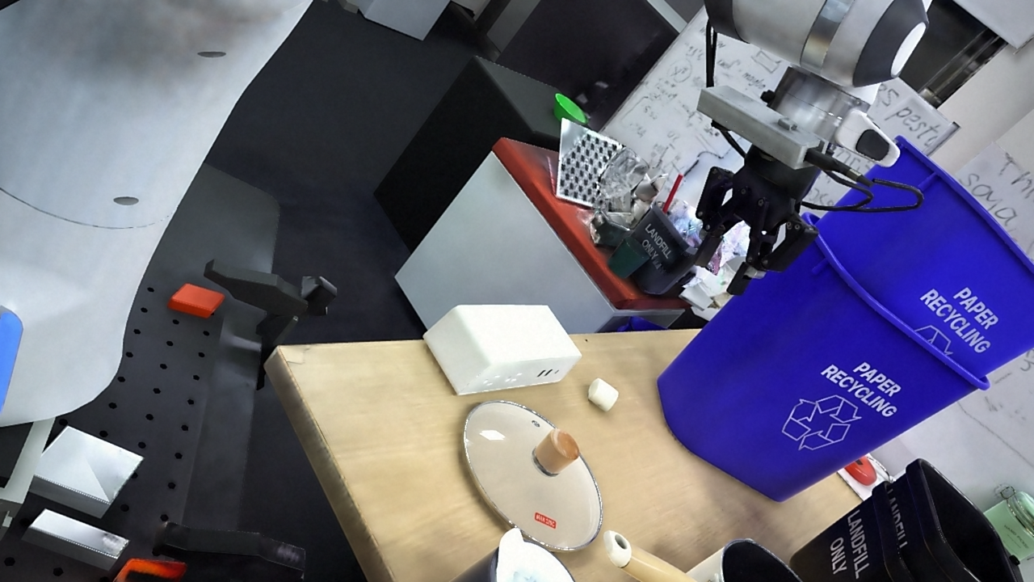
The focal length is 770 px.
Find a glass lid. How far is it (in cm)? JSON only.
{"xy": [531, 486], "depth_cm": 71.2}
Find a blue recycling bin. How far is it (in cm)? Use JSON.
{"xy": [821, 347], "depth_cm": 89.5}
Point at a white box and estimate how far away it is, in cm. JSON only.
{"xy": [469, 339], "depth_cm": 77.1}
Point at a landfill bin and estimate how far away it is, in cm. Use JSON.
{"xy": [670, 265], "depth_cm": 177.2}
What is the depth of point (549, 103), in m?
2.446
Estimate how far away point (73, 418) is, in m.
0.515
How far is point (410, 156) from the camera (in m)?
2.434
